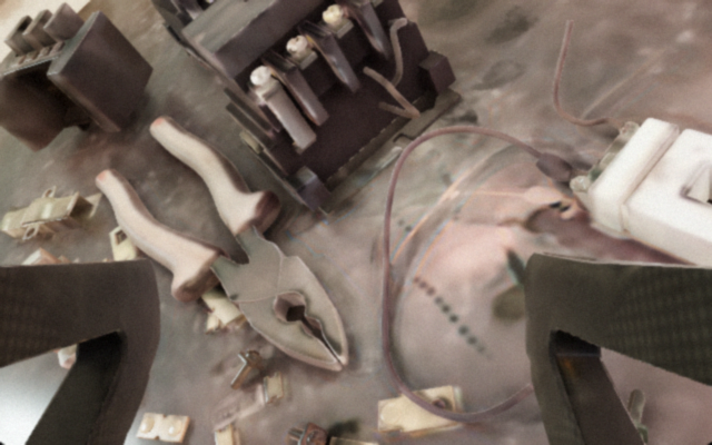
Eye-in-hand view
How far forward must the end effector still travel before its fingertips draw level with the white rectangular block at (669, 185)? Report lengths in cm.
8.4 centimeters.
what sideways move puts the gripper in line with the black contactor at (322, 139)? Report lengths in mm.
12 millimeters left.
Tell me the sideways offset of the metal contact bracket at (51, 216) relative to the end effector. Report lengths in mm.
177 millimeters left.
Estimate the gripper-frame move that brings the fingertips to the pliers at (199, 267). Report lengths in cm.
6.5 centimeters left, then 6.1 centimeters down, then 14.6 centimeters forward.
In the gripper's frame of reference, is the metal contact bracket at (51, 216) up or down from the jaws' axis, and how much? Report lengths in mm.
70 millimeters down.
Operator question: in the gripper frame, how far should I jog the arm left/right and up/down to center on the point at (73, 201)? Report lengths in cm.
16.1 centimeters left, then 6.0 centimeters down.
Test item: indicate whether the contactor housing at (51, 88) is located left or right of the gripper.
Left.
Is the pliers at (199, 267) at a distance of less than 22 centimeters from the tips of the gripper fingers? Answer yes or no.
Yes.
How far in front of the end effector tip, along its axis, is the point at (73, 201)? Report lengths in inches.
9.3 inches.
